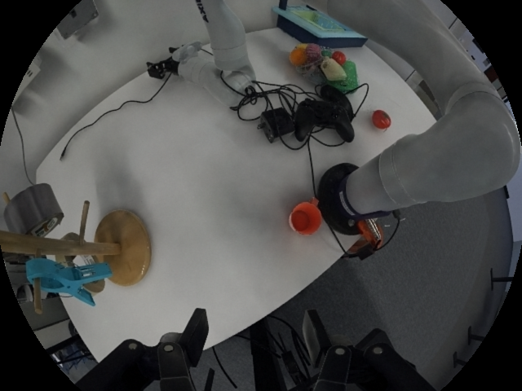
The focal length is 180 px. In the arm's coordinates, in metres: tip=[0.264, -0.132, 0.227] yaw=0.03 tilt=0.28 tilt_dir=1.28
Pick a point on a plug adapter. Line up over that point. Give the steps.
Plug adapter: at (270, 122)
Spot straight below the gripper: (248, 269)
Offset right in the picture ≈ 0.036 m
Offset up in the picture ≈ 0.279 m
Picture right, in the arm's axes = (cos(yaw), sin(yaw)) = (cos(0.03), sin(0.03)) = (1.000, 0.030)
Picture up, in the arm's axes = (-sin(yaw), cos(yaw)) = (-0.030, 1.000)
Move = offset right × picture right + offset up × picture up = 0.036 × (1.000, 0.030) + 0.279 × (-0.030, 1.000) = (0.028, 0.280) m
Target = tip + move = (0.264, -0.132) + (0.028, 0.280) = (0.292, 0.148) m
Length of the move = √(0.028² + 0.280²) = 0.281 m
Lined up before moving (within 0.02 m)? 0.281 ≥ 0.02, so no
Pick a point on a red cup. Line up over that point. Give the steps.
Red cup: at (304, 215)
Spot straight below the gripper: (248, 269)
Offset right in the picture ≈ 0.110 m
Offset up in the picture ≈ 0.104 m
Picture right, in the arm's axes = (cos(yaw), sin(yaw)) = (cos(0.03), sin(0.03)) = (1.000, 0.030)
Picture up, in the arm's axes = (-sin(yaw), cos(yaw)) = (-0.030, 1.000)
Move = offset right × picture right + offset up × picture up = 0.110 × (1.000, 0.030) + 0.104 × (-0.030, 1.000) = (0.107, 0.107) m
Target = tip + move = (0.264, -0.132) + (0.107, 0.107) = (0.371, -0.025) m
Length of the move = √(0.107² + 0.107²) = 0.151 m
Lined up before moving (within 0.02 m)? 0.151 ≥ 0.02, so no
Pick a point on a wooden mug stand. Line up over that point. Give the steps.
Wooden mug stand: at (132, 240)
Spot straight below the gripper: (248, 269)
Offset right in the picture ≈ -0.235 m
Offset up in the picture ≈ 0.039 m
Picture right, in the arm's axes = (cos(yaw), sin(yaw)) = (cos(0.03), sin(0.03)) = (1.000, 0.030)
Picture up, in the arm's axes = (-sin(yaw), cos(yaw)) = (-0.030, 1.000)
Move = offset right × picture right + offset up × picture up = -0.235 × (1.000, 0.030) + 0.039 × (-0.030, 1.000) = (-0.236, 0.032) m
Target = tip + move = (0.264, -0.132) + (-0.236, 0.032) = (0.028, -0.100) m
Length of the move = √((-0.236)² + 0.032²) = 0.238 m
Lined up before moving (within 0.02 m)? 0.238 ≥ 0.02, so no
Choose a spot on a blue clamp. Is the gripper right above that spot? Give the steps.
Blue clamp: at (101, 270)
Spot straight below the gripper: (248, 269)
Offset right in the picture ≈ -0.195 m
Offset up in the picture ≈ 0.000 m
Picture right, in the arm's axes = (cos(yaw), sin(yaw)) = (cos(0.03), sin(0.03)) = (1.000, 0.030)
Picture up, in the arm's axes = (-sin(yaw), cos(yaw)) = (-0.030, 1.000)
Move = offset right × picture right + offset up × picture up = -0.195 × (1.000, 0.030) + 0.000 × (-0.030, 1.000) = (-0.195, -0.006) m
Target = tip + move = (0.264, -0.132) + (-0.195, -0.006) = (0.069, -0.138) m
Length of the move = √((-0.195)² + (-0.006)²) = 0.195 m
Lined up (within 0.02 m)? 0.195 ≥ 0.02, so no
